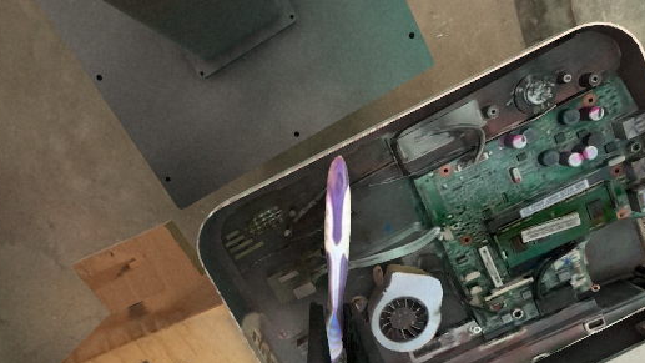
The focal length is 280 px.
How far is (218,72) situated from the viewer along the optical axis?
45.2cm

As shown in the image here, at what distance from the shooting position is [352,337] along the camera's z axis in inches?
5.05

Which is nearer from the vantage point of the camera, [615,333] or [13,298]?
[615,333]

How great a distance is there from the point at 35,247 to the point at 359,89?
123.9 cm

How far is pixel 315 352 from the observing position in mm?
115

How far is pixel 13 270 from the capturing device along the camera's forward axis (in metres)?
0.94

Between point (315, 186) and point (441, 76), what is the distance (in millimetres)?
858

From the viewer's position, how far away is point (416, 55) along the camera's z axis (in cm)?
47.0

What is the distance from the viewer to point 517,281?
193 millimetres

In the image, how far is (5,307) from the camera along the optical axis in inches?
38.14

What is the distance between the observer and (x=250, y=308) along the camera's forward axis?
19.4cm

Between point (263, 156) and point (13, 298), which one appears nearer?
point (263, 156)

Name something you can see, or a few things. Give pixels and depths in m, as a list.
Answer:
- cooling fan (388,309): 0.193 m

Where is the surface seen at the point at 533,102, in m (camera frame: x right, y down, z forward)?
(0.116, -0.044, 0.165)

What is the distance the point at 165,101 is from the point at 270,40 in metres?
0.20

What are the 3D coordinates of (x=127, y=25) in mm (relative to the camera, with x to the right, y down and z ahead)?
(-318, -253, 425)

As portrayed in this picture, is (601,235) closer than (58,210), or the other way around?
(601,235)

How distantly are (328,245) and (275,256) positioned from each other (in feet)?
0.19
